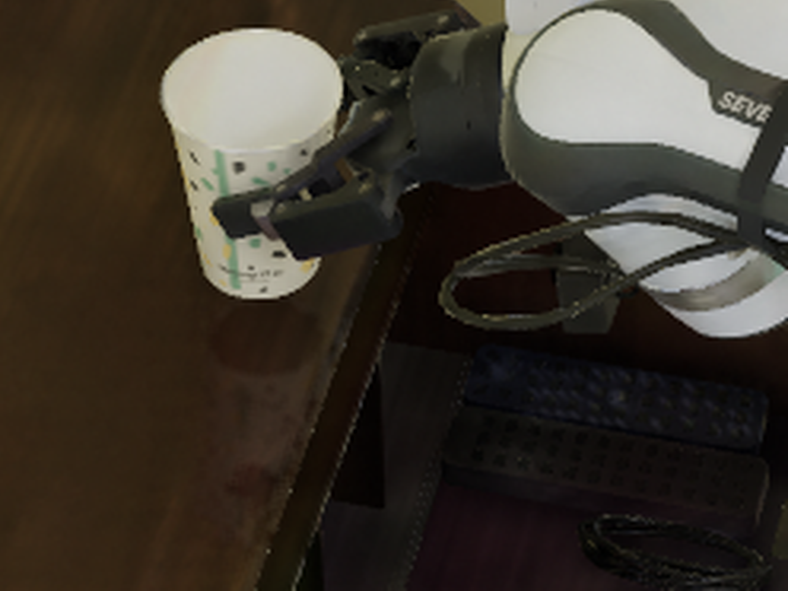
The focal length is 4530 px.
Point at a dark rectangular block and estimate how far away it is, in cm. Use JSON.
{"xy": [583, 455], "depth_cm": 248.0}
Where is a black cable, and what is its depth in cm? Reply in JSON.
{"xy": [672, 570], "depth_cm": 242.1}
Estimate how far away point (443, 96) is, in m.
2.093
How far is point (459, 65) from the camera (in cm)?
209.2
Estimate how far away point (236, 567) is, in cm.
213.4
